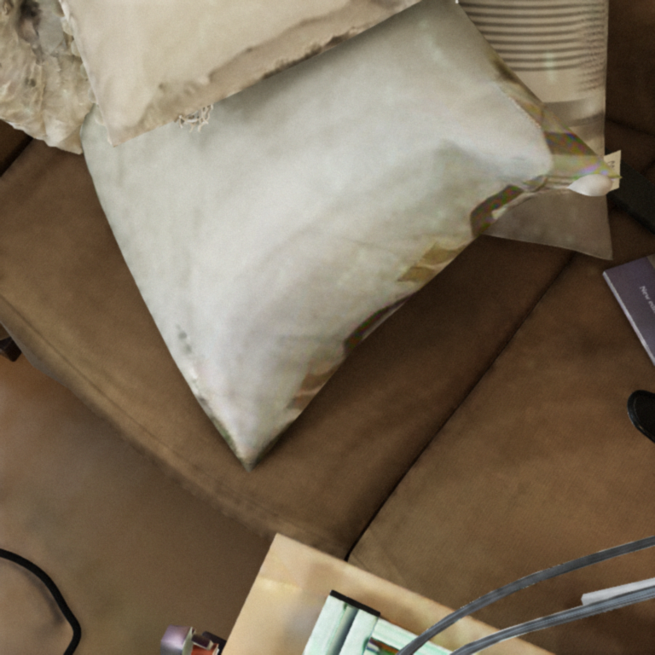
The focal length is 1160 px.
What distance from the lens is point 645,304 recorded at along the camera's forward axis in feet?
3.960

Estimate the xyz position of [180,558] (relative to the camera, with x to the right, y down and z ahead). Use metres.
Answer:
(-0.200, 0.314, 1.572)

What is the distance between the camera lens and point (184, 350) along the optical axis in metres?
1.101

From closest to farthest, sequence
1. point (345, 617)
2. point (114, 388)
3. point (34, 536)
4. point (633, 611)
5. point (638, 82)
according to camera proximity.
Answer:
point (345, 617) → point (633, 611) → point (114, 388) → point (638, 82) → point (34, 536)

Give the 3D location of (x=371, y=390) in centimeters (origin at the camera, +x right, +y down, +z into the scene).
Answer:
(4.5, 6.4, 117.6)

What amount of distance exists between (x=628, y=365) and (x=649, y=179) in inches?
9.20

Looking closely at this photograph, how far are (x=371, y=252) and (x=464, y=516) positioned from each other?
0.290m

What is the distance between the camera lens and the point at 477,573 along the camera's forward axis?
110.7 cm

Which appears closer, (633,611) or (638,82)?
(633,611)

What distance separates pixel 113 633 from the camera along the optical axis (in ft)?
5.044

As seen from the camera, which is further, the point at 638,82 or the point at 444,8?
the point at 638,82

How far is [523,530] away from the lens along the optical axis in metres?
1.120

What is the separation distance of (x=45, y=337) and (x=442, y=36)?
51.1 centimetres

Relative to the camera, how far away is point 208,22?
93.4cm

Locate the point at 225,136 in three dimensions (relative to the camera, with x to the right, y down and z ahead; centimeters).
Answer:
(-9.1, -17.1, 103.3)

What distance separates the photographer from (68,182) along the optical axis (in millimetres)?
1255

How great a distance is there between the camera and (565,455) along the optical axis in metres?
1.148

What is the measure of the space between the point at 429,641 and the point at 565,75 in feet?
1.903

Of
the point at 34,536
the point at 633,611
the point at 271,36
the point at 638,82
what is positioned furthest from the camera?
the point at 34,536

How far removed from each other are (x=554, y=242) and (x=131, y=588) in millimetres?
758

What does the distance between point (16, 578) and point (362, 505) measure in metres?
0.634

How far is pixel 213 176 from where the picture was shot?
1.040 metres

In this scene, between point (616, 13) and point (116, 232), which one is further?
point (616, 13)
